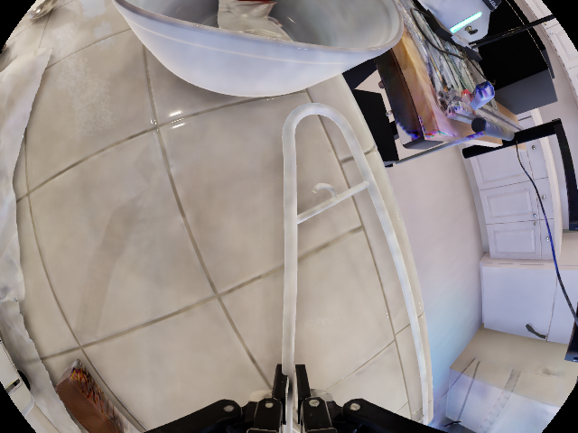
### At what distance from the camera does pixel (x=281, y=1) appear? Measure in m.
Roughly 0.141 meters

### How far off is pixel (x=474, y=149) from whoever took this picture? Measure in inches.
Roughly 18.8 inches

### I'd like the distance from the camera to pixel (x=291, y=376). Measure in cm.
Roughly 11.1 centimeters

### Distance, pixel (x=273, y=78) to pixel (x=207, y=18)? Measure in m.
Roughly 0.120 meters

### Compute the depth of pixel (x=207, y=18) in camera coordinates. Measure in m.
Roughly 0.127 meters

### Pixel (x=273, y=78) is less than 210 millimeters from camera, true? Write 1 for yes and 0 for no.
1

